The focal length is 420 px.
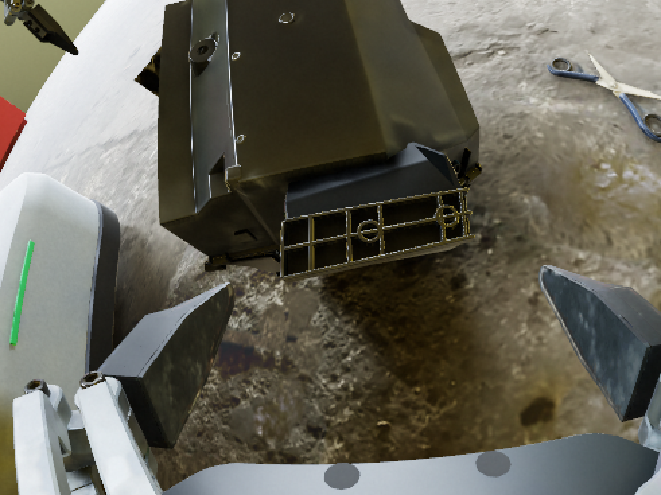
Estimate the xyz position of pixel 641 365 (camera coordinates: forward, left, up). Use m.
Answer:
(0.065, -0.062, -0.024)

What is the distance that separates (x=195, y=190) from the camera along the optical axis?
0.245 m

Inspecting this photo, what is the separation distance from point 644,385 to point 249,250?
0.281 meters

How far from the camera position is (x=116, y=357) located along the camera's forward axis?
0.080m

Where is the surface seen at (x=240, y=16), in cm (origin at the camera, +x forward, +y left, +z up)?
(23.3, 5.9, 14.6)

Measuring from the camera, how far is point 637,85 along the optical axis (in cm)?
35.9

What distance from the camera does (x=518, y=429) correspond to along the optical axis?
30.6cm

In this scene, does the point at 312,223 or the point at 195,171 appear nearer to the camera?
the point at 312,223

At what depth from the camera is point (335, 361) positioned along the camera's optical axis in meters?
0.423

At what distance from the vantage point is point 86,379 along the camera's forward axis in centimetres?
6.6

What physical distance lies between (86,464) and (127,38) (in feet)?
6.466

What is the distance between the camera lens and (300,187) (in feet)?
0.671

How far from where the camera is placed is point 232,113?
21.4 cm

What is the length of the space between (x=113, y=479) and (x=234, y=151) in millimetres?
187

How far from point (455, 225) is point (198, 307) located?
0.118 metres

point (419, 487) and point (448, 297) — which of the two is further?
point (448, 297)

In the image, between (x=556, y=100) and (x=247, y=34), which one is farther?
(x=556, y=100)
